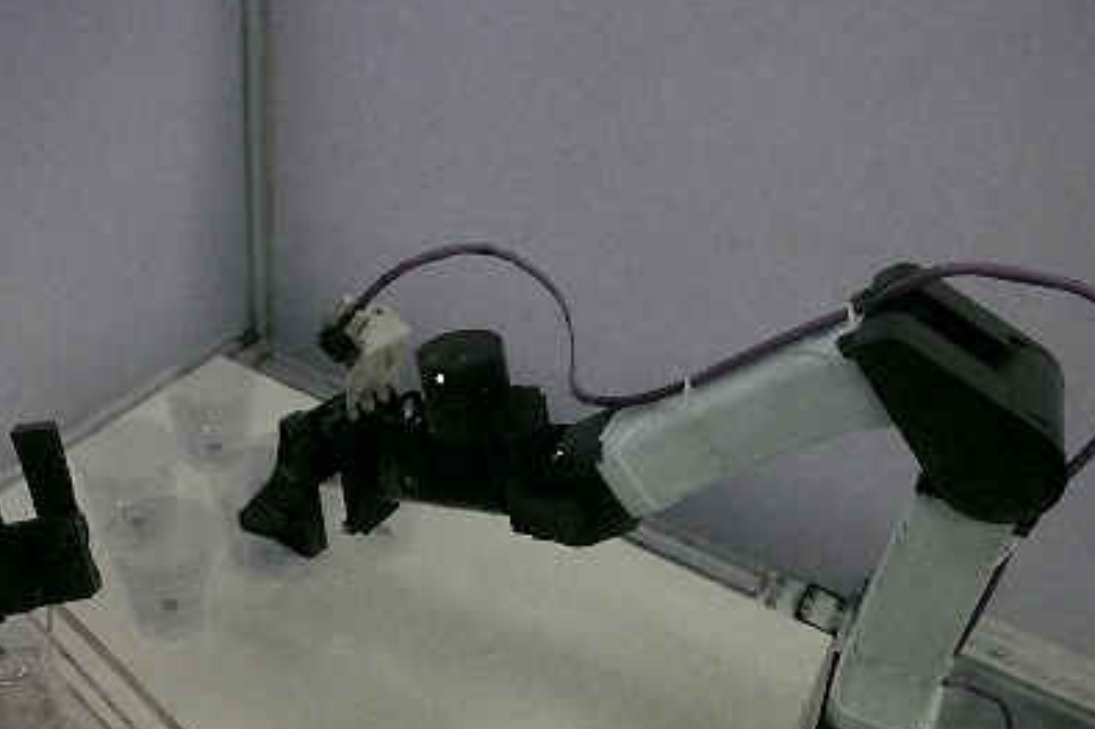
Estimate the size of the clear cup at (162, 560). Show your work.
Actual size ≈ 11.3 cm
Edge pixels: (162, 496), (162, 640)
Size in the image = 640 - 496 = 144 px
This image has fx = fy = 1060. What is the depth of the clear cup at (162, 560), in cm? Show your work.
Distance from the camera = focal length · actual size / size in the image = 1060 · 11.3 / 144 = 83.2 cm
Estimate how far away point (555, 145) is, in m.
0.98
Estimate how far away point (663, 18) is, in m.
0.88
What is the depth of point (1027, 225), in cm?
82.0
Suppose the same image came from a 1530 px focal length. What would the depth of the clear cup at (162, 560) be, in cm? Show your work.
Distance from the camera = focal length · actual size / size in the image = 1530 · 11.3 / 144 = 120.1 cm
